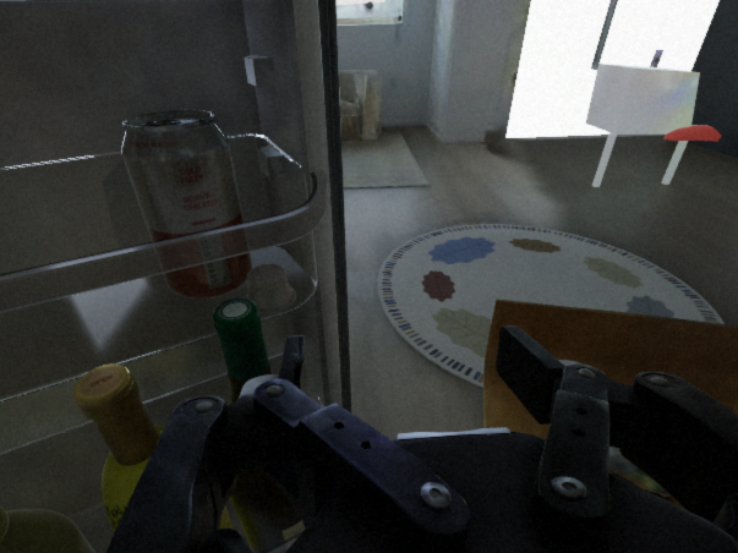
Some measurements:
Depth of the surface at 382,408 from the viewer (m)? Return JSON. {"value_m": 1.31}
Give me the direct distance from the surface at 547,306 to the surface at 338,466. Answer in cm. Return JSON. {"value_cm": 58}
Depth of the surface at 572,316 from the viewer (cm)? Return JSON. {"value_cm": 59}
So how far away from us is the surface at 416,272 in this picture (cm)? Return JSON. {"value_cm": 204}
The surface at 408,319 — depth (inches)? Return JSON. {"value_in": 67}
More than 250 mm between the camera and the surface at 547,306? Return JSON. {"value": true}
